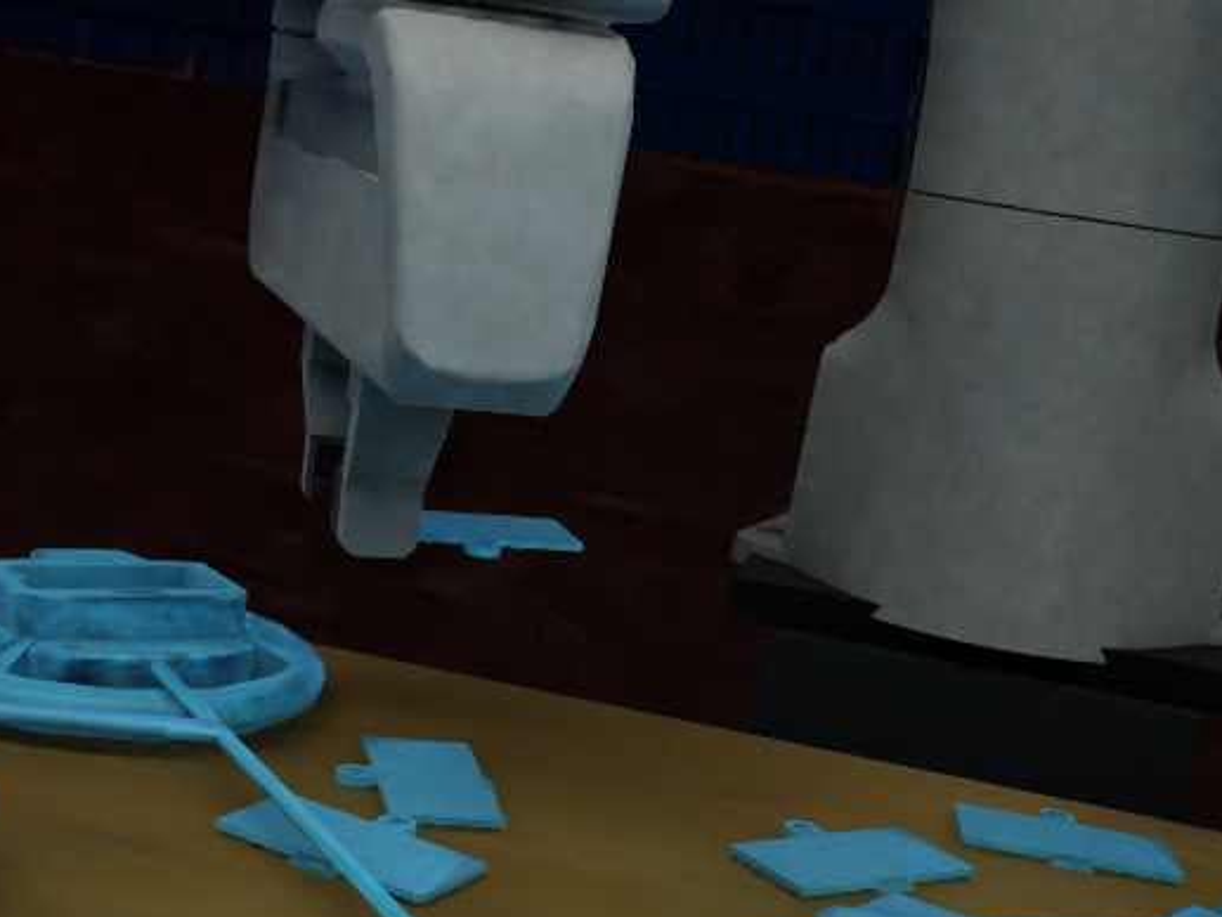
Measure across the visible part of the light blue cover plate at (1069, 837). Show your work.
Physical span: about 5.4 cm
Edges: (955, 812), (1181, 870)
Apparent span = sqrt((1181 - 955)^2 + (870 - 812)^2) = 233 px
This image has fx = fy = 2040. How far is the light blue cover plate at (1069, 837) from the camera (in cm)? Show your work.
Depth = focal length * physical span / apparent span = 2040 * 5.4 / 233 = 47.3 cm
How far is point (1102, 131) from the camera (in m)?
0.642
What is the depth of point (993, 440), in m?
0.662
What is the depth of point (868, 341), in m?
0.702
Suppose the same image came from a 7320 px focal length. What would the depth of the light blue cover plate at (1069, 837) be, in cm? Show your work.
Depth = focal length * physical span / apparent span = 7320 * 5.4 / 233 = 169.6 cm
